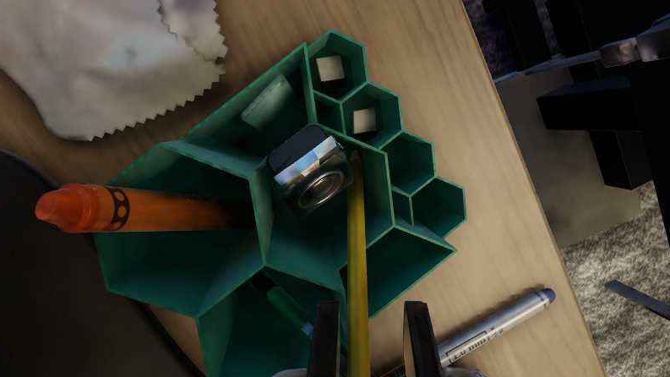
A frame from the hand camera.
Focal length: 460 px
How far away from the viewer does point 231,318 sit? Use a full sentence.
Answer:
The estimated depth of point 231,318 from the camera is 0.220m.
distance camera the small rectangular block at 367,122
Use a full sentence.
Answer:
The camera sees the small rectangular block at 367,122 at a depth of 0.236m.
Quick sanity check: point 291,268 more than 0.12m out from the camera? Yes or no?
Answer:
Yes.
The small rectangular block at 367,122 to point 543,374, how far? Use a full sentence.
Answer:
Measured point to point, the small rectangular block at 367,122 and point 543,374 are 0.188m apart.
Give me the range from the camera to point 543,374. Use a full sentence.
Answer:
In this image, the depth of point 543,374 is roughly 0.273m.
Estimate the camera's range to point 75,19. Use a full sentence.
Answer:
The z-distance from the camera to point 75,19 is 0.213m.
